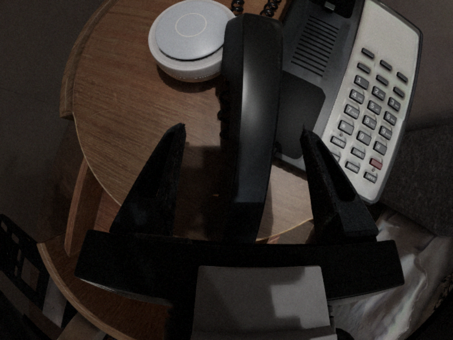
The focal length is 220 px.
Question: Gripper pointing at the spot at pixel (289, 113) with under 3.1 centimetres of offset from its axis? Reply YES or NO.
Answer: NO

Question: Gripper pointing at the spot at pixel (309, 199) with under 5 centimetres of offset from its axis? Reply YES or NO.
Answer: NO

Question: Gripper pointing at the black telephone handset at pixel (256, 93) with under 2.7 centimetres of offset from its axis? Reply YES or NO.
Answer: YES

